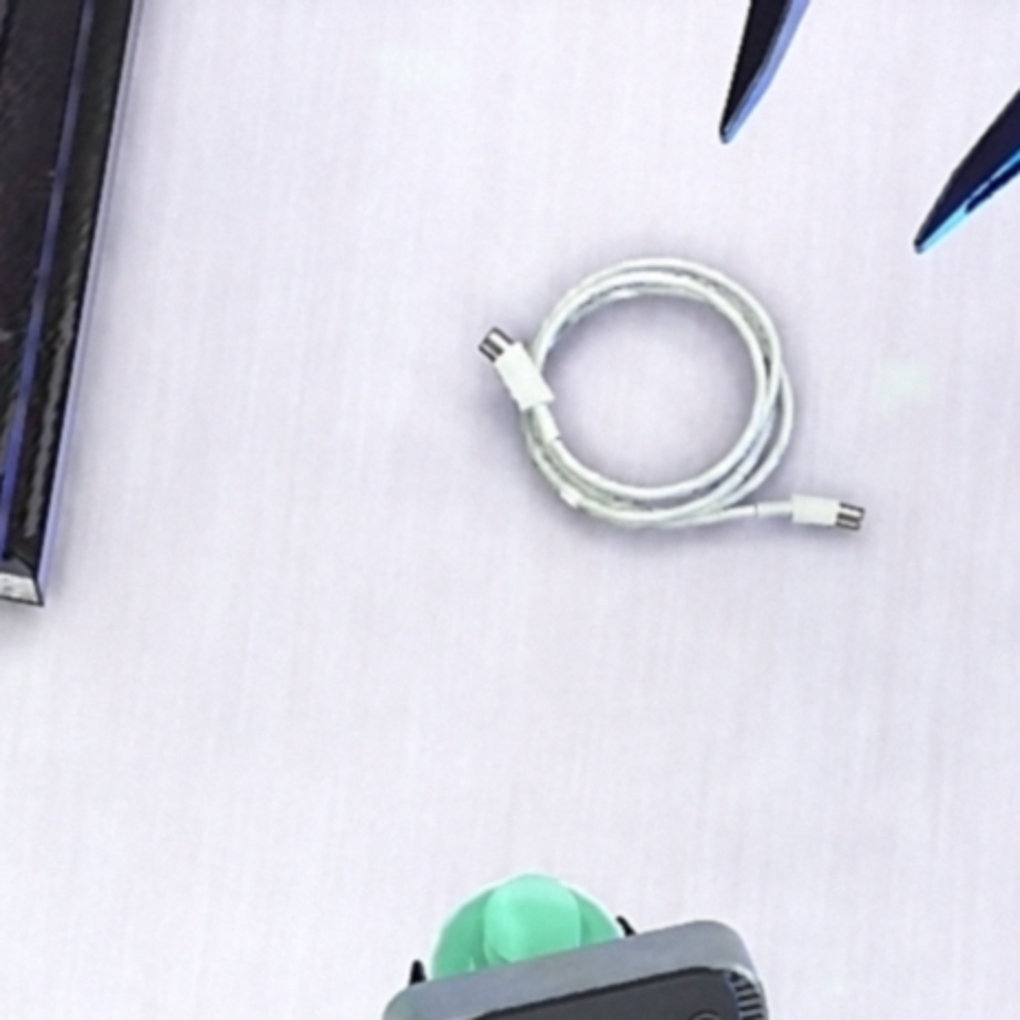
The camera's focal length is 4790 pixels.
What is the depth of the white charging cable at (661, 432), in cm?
130.8
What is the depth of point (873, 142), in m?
1.326
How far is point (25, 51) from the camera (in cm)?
129.4
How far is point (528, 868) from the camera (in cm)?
128.1
